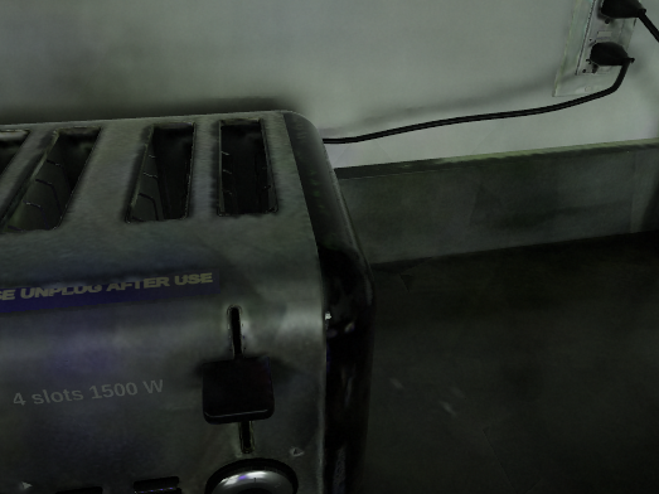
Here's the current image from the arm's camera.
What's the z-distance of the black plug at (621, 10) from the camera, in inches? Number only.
19
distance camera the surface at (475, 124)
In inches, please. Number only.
22
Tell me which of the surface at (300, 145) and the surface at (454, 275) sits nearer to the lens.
surface at (300, 145)
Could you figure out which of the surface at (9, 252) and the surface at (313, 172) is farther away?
surface at (313, 172)
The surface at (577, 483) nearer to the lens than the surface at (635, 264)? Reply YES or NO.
YES.
